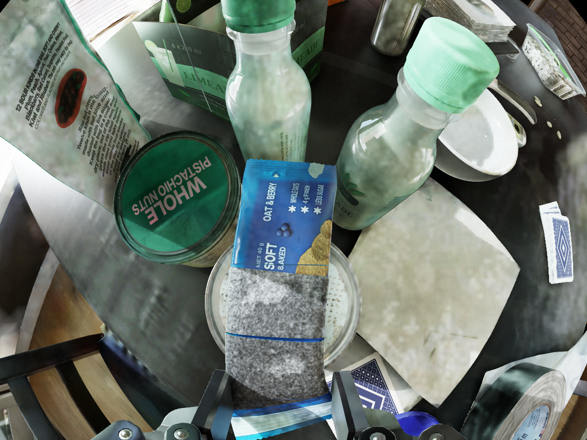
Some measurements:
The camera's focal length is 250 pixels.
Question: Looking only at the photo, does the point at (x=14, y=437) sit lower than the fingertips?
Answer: yes

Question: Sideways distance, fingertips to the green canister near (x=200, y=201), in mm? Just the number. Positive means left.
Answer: 49

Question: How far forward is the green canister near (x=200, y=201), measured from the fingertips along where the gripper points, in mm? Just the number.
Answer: 45

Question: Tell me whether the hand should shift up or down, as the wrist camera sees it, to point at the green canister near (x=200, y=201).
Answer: up

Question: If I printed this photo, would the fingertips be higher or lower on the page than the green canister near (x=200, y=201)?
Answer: lower

